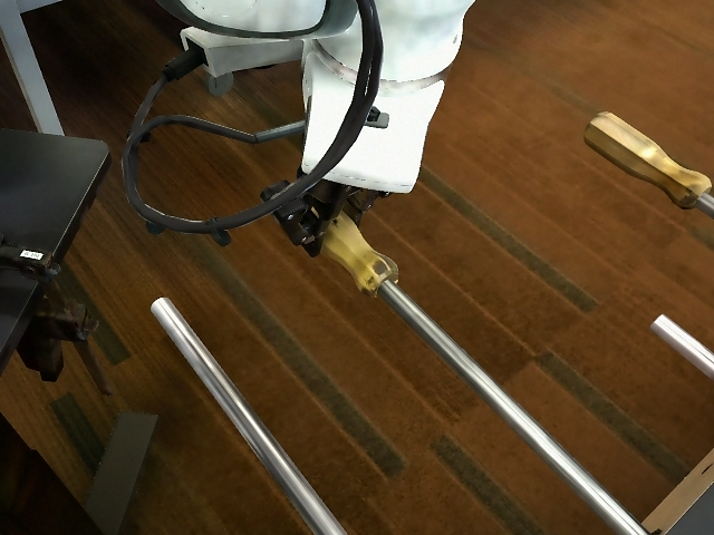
**Give me the depth of the rod seen at (373, 272). (in m) Round it. Answer in a sentence.**
Its depth is about 0.5 m.

**Give me the depth of the spot at (140, 508). (in m) Round it. Answer in a sentence.**
Its depth is about 1.2 m.

**Give me the depth of the spot at (667, 331). (in m) Round it. Answer in a sentence.**
Its depth is about 0.5 m.

**Give me the depth of the spot at (193, 440). (in m) Round it. Answer in a sentence.**
Its depth is about 1.3 m.

**Give me the depth of the spot at (425, 195). (in m) Round it. Answer in a sentence.**
Its depth is about 1.8 m.

**Give me the depth of the spot at (20, 11). (in m) Round it. Answer in a sentence.**
Its depth is about 1.5 m.

**What's the range from the camera to the spot at (299, 168)? (in m) Round it. Tell me briefly.**
Approximately 0.5 m.

